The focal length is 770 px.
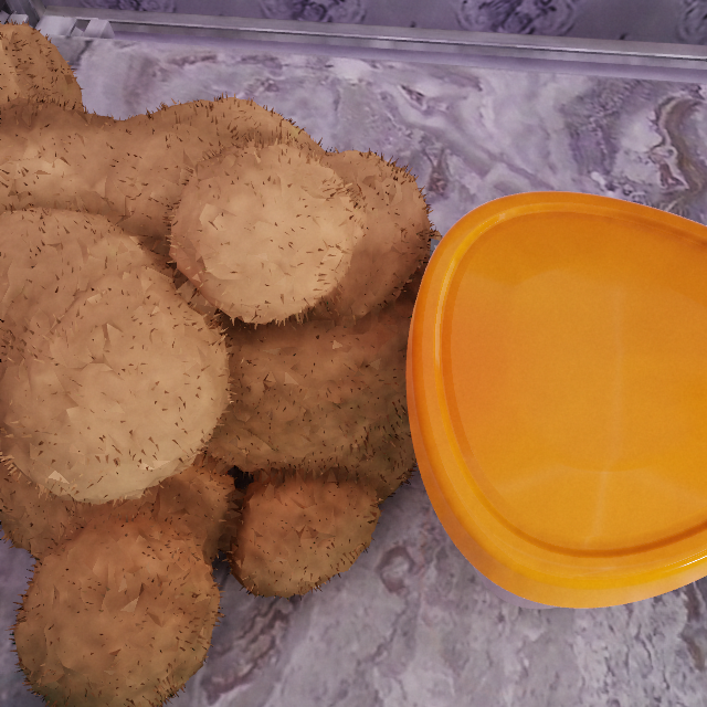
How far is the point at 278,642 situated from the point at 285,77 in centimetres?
25.1

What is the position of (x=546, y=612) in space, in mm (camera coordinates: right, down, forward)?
(60, 80, 238)

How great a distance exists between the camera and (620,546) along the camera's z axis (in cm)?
14.6

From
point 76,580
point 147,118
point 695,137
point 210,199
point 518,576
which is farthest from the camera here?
point 695,137

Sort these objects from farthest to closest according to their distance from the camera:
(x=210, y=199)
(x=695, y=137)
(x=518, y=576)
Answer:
1. (x=695, y=137)
2. (x=210, y=199)
3. (x=518, y=576)

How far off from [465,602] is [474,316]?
0.111 m

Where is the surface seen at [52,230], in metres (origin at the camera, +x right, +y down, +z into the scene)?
(-0.072, -0.029, 0.185)

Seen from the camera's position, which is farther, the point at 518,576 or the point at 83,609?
the point at 83,609

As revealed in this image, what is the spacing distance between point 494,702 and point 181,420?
0.436 ft

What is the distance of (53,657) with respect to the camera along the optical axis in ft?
0.612

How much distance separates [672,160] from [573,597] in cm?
23.1

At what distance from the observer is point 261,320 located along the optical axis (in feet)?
0.590

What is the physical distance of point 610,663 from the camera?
230 mm

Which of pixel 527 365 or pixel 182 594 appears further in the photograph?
pixel 182 594

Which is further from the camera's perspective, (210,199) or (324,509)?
(324,509)

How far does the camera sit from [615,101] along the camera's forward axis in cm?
33.7

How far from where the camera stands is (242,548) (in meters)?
0.225

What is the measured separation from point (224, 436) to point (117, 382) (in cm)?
5.7

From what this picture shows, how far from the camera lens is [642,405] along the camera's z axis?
15.7cm

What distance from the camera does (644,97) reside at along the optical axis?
0.337 meters

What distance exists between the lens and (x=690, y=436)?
153mm

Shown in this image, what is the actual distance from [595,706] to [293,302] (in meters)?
0.151

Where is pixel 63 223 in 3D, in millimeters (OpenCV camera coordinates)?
(-70, -31, 187)
